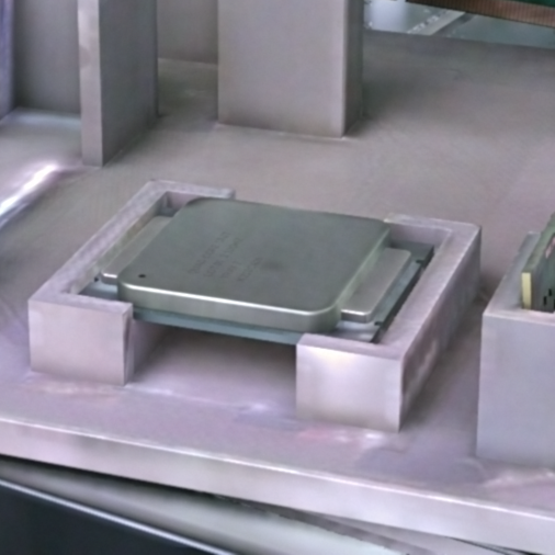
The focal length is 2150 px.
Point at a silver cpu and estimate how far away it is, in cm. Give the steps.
Position in the image: (315, 267)
Endpoints: (118, 252), (407, 291)
Size in pixels = √((407 − 118)² + (291 − 252)²) = 292 px
Real size ≈ 5.2 cm
Depth = focal length × real size ÷ size in pixels = 2150 × 5.2 ÷ 292 = 38.3 cm
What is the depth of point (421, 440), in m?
0.346
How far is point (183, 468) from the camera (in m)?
0.344
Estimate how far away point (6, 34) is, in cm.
48.4
